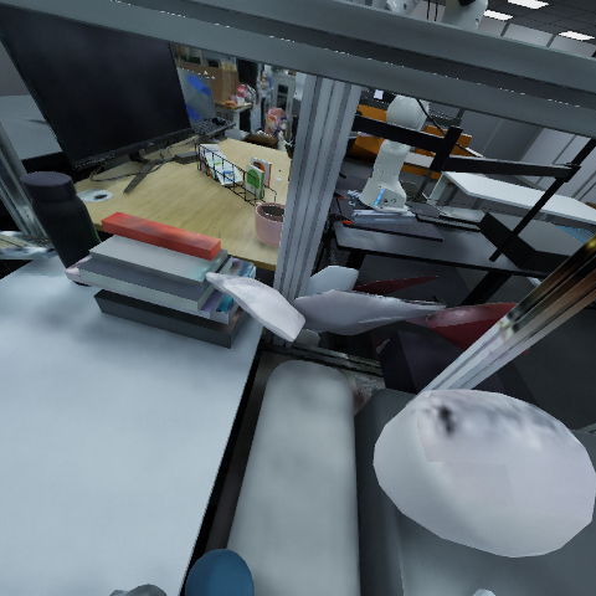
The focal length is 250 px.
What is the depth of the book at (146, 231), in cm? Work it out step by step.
Real size ≈ 22.2 cm
Edges: (103, 219), (219, 251)
Size in pixels = sqrt((219 - 103)^2 + (251 - 219)^2) = 120 px
Depth = focal length * real size / size in pixels = 250 * 22.2 / 120 = 46.2 cm
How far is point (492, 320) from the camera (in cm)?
37.7
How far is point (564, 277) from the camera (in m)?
0.221
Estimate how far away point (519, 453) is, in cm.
16.5
